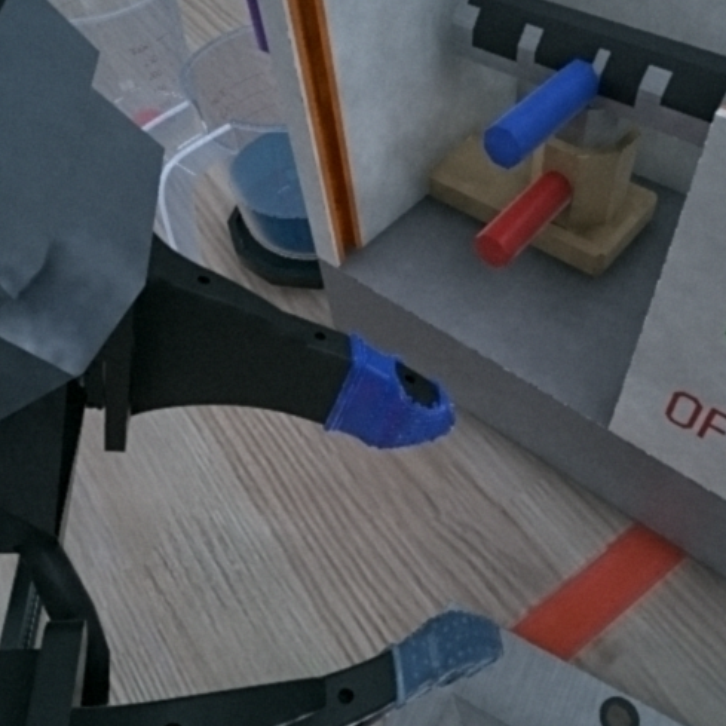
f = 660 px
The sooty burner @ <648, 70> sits 20.4 cm from the camera.
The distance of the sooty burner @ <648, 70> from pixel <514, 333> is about 10.0 cm.
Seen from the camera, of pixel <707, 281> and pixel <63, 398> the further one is pixel <707, 281>.
